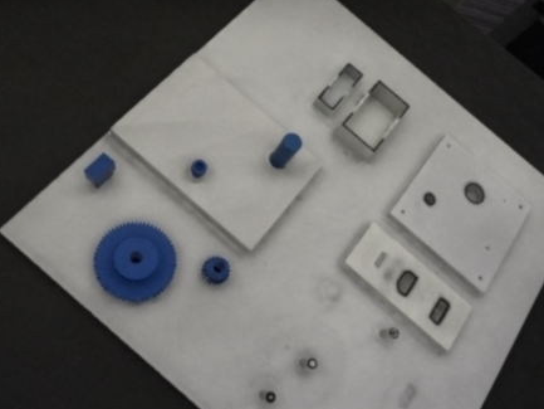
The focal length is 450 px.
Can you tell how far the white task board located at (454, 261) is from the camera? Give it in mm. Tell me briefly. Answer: Looks like 416 millimeters.
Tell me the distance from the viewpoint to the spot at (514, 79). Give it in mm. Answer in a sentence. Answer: I'd say 528 millimeters.
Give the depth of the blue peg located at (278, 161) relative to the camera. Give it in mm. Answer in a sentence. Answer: It's about 376 millimeters away.
